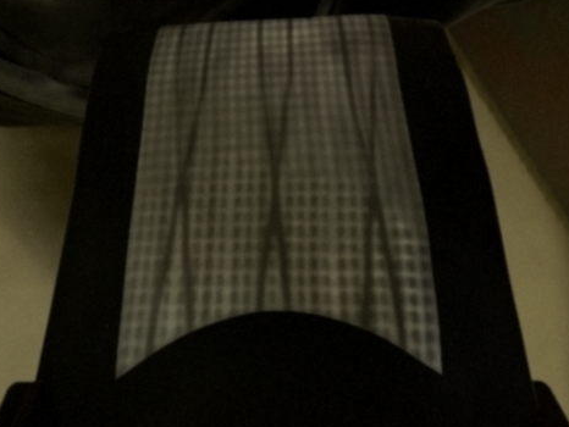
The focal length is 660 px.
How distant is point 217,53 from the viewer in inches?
6.05

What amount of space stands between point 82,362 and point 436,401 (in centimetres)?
6.2

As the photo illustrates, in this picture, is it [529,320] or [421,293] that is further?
[529,320]

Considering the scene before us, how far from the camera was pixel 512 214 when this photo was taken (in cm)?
50.1

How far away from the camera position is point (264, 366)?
0.12m

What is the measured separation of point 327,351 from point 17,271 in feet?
0.81

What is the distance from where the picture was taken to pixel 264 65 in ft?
0.49

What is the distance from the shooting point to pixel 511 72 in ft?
1.53

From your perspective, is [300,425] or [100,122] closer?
[300,425]

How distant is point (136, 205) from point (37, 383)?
39 millimetres

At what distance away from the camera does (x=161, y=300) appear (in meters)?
0.12

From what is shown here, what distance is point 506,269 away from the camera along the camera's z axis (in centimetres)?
12.5

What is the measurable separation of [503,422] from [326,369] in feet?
0.10

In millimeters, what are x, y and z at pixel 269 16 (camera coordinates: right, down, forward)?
(-9, -115, 383)

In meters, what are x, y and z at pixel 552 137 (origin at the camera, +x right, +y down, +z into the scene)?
(0.185, -0.053, 0.467)

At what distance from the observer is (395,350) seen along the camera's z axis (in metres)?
0.12

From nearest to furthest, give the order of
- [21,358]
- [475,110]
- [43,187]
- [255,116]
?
[255,116] → [21,358] → [43,187] → [475,110]
